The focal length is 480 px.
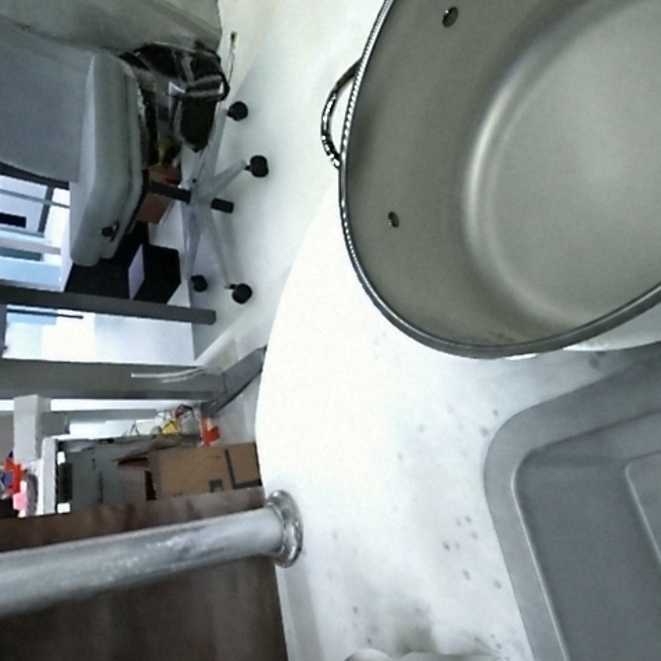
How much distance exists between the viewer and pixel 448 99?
17.9cm

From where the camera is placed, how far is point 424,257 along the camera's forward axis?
0.174 meters

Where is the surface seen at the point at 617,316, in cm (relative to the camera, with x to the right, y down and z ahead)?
(5.5, -0.2, 8.6)

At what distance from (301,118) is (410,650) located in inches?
58.74

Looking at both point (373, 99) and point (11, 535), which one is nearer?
point (373, 99)

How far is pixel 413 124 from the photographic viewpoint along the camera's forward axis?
17.7 cm

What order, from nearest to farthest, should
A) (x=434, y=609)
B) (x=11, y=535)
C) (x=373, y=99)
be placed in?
(x=373, y=99)
(x=434, y=609)
(x=11, y=535)

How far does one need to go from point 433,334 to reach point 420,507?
0.109 m

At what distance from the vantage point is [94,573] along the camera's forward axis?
0.220 m

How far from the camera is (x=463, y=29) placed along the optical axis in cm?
16.4

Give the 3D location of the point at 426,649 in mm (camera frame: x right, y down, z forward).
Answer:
(43, 135, 191)

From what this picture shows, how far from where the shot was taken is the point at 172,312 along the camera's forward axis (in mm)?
1792

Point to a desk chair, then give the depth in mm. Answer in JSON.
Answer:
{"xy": [39, 118], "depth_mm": 1474}

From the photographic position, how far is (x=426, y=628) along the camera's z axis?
0.192m

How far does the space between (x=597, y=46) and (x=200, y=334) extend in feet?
6.412

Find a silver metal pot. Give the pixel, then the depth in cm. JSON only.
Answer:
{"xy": [534, 40], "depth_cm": 17.1}

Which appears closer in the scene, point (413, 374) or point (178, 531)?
point (413, 374)

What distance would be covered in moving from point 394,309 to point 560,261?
66 mm

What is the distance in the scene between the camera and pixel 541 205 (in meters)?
0.168
